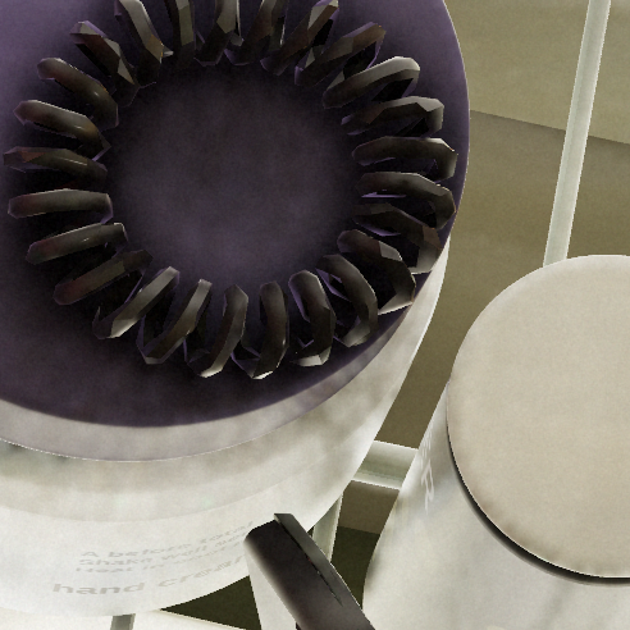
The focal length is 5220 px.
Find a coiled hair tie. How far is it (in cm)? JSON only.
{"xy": [393, 106], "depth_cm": 63.8}
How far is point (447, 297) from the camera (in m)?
1.546
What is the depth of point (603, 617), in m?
0.649
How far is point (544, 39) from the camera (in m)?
1.313
